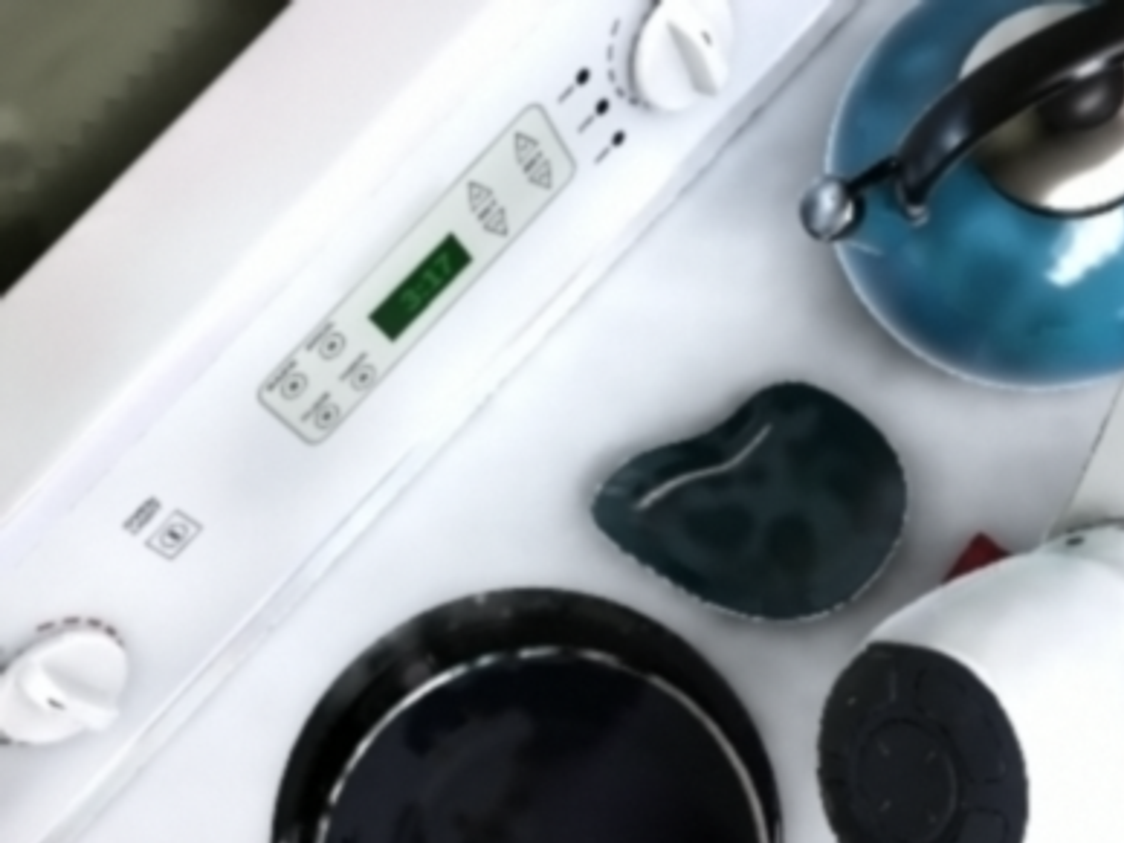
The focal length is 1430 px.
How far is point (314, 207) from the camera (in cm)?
48.0
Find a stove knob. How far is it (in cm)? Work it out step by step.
Pixel: (670, 62)
Opposite edges: (635, 55), (727, 55)
Size in the image = 727 − 635 = 92 px
True size ≈ 3.4 cm
Distance = focal length × true size / size in the image = 1430 × 3.4 / 92 = 52.8 cm
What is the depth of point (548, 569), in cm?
70.8
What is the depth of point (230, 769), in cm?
69.8
